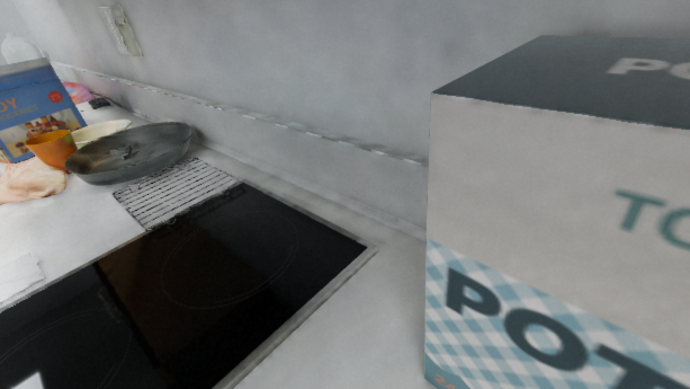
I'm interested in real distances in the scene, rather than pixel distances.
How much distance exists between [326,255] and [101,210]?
0.434m

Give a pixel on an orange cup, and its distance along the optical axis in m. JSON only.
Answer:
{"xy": [45, 150], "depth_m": 0.667}

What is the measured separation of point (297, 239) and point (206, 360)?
17.0 cm

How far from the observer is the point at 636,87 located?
0.381ft

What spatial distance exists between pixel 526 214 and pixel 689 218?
4.6cm

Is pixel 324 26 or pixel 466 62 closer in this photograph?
pixel 466 62

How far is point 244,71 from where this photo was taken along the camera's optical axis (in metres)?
0.544

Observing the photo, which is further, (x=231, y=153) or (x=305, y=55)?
(x=231, y=153)

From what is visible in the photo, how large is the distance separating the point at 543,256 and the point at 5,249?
2.317ft

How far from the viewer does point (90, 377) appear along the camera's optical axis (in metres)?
0.303

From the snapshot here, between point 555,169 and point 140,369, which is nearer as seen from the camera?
point 555,169

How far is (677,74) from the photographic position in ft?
0.399

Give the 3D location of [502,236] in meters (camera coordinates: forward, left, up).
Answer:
(0.146, -0.070, -0.019)

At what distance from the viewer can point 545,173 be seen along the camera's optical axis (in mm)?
120

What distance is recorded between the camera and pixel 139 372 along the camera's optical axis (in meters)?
0.301

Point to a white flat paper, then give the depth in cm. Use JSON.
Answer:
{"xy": [28, 274], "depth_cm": 44.3}

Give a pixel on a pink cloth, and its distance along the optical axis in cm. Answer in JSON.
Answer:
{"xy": [45, 183], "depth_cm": 65.5}

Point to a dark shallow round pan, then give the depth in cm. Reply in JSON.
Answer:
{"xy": [164, 148], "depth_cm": 76.6}

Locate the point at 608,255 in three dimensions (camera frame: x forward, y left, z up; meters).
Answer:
(0.118, -0.095, -0.022)

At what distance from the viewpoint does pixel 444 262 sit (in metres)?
0.182

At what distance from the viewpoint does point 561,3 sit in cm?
22.8
